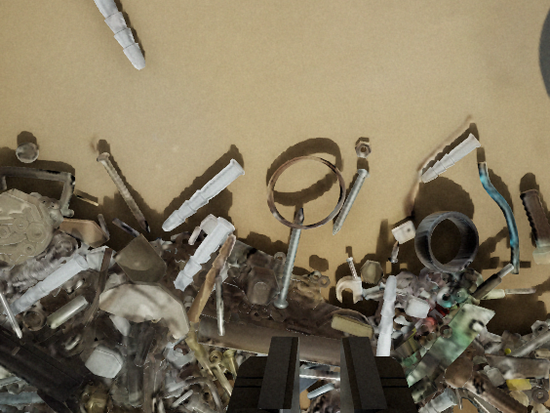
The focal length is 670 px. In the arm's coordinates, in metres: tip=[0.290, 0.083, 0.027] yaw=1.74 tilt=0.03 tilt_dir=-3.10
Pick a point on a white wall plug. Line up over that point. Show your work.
White wall plug: at (104, 4)
Going straight down, the gripper lands at: (316, 263)
Offset right in the image ≈ -0.077 m
Offset up in the image ≈ 0.098 m
Image right, in the arm's axes = (cos(yaw), sin(yaw)) = (cos(1.74), sin(1.74)) = (-0.168, 0.986)
Image up, in the arm's axes = (-sin(yaw), cos(yaw)) = (-0.986, -0.168)
Move = offset right × image right + offset up × image up = -0.077 × (-0.168, 0.986) + 0.098 × (-0.986, -0.168) = (-0.084, -0.092) m
Goal = tip + move = (0.290, 0.083) + (-0.084, -0.092) = (0.206, -0.009) m
Length of the move = √((-0.084)² + (-0.092)²) = 0.125 m
Lined up already (within 0.02 m)? 0.125 ≥ 0.02, so no
